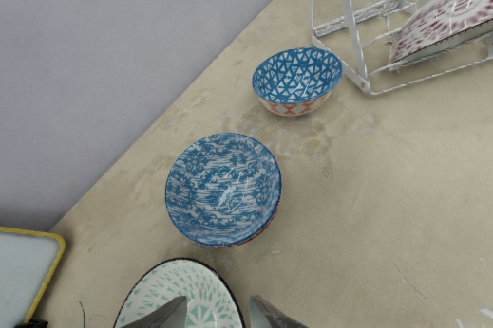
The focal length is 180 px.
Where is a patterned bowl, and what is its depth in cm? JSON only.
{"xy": [309, 77], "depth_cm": 28.2}
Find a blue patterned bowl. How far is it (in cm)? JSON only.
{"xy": [230, 209], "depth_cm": 20.9}
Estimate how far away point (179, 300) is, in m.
0.083
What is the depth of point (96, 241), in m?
0.270
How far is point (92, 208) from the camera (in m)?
0.306
